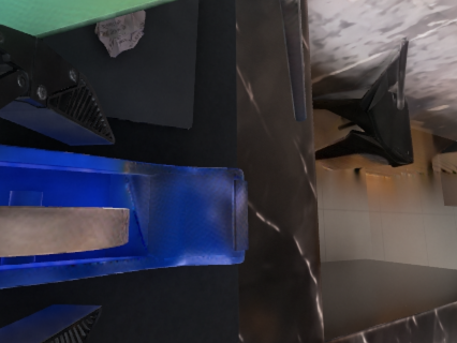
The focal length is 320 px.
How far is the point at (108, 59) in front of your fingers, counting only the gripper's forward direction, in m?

About 0.016 meters.

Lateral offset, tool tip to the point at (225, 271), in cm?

About 7.0 centimeters right, I think.

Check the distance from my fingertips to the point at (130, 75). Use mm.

approx 108 millimeters

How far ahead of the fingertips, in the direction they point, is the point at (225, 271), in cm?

It's 8.7 centimeters.

